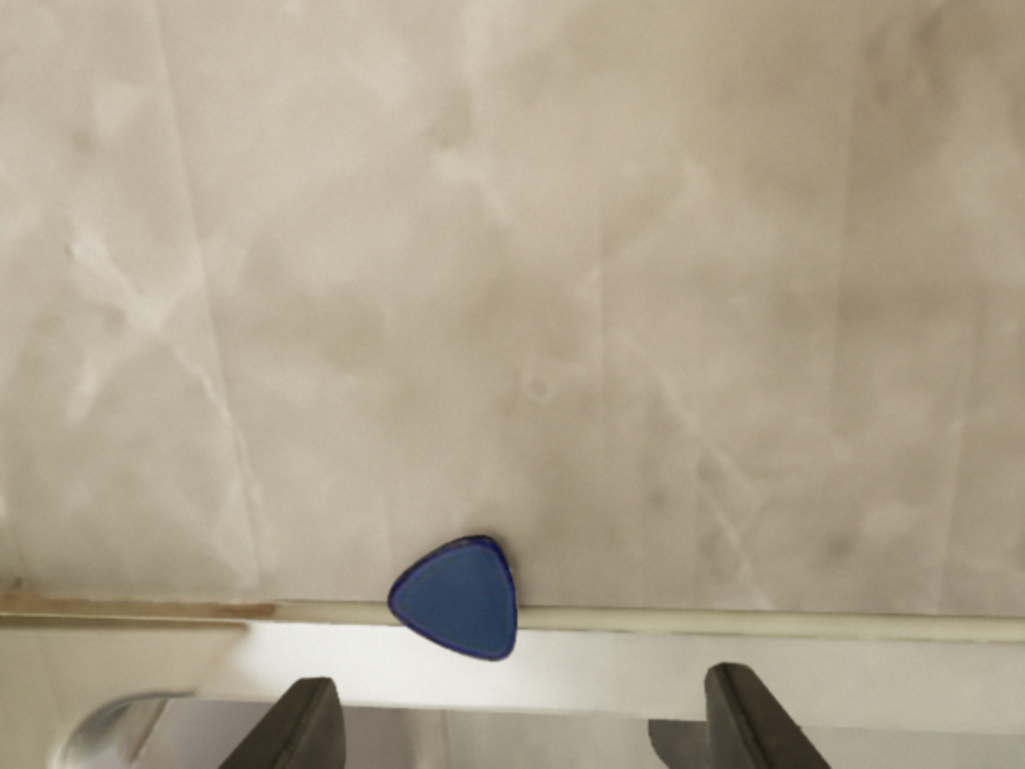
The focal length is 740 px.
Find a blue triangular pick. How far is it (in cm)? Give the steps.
Location: (446, 585)
Edge pixels: (387, 598), (517, 598)
Span in the image = 517 − 387 = 130 px
True span ≈ 2.9 cm
Distance from the camera = focal length × true span / span in the image = 740 × 2.9 / 130 = 16.5 cm
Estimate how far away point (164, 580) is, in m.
0.169
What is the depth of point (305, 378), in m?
0.150
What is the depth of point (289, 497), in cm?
15.8
